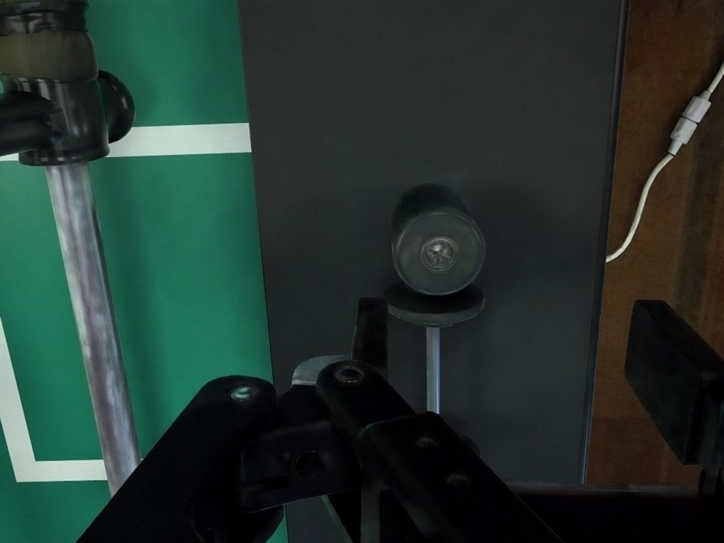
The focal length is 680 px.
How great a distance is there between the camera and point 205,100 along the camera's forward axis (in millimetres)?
323

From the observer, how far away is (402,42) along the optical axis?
20.3 centimetres

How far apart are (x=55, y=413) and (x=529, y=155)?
30.7cm

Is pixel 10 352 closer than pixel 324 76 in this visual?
No

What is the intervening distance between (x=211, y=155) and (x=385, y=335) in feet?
0.711

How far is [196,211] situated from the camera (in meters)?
0.342

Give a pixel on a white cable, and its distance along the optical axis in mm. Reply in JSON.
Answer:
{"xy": [697, 107], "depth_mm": 1023}

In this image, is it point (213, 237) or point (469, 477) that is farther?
point (213, 237)

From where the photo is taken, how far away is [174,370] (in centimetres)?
37.3

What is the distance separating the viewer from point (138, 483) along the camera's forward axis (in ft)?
0.307

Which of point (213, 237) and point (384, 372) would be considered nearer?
point (384, 372)

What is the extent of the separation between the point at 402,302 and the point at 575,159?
72mm

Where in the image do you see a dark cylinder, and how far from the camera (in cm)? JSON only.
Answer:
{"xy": [434, 252], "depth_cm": 19.2}

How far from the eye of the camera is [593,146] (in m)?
0.213

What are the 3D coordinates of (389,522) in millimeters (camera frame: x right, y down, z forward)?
(4, 37, 100)

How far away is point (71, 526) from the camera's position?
0.411 m

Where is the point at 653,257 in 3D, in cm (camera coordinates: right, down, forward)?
(48.8, -2.4, 112.9)

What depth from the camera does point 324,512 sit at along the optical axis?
26.4 cm

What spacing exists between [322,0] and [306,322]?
105 mm
